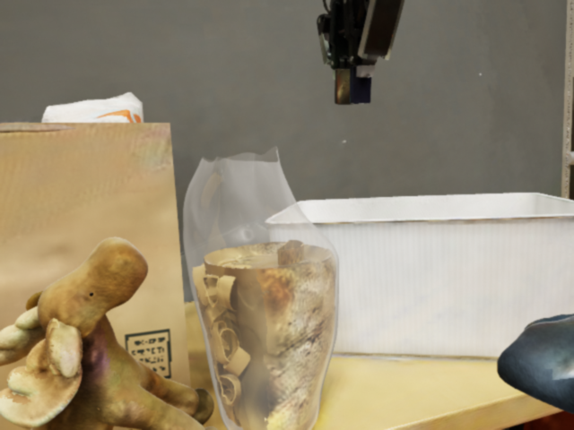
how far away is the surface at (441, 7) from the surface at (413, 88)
177 mm.

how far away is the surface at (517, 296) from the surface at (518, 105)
704 mm.

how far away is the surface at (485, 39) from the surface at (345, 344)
786 mm.

